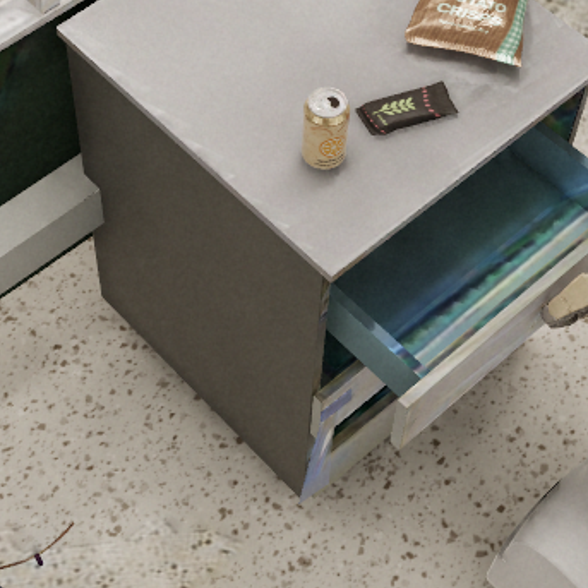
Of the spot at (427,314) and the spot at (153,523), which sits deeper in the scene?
the spot at (153,523)
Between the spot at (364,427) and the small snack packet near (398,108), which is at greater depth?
the spot at (364,427)
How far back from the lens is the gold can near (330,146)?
205 cm
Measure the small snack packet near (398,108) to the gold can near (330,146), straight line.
16 cm
